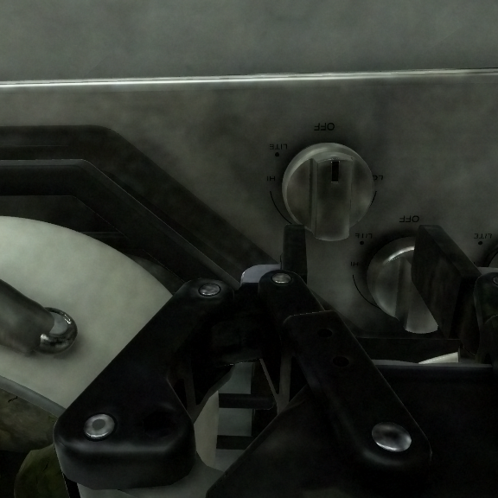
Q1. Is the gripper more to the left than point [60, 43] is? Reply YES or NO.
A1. NO

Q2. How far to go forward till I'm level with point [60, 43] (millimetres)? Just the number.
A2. 98

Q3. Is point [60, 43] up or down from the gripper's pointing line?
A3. up

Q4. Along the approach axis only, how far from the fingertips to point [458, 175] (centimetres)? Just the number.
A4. 8.8

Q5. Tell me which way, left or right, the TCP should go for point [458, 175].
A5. right

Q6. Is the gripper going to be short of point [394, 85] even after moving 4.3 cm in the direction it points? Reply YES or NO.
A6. YES

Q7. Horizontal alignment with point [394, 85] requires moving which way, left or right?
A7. right

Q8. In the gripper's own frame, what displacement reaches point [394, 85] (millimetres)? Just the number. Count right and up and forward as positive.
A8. [28, 42, 92]

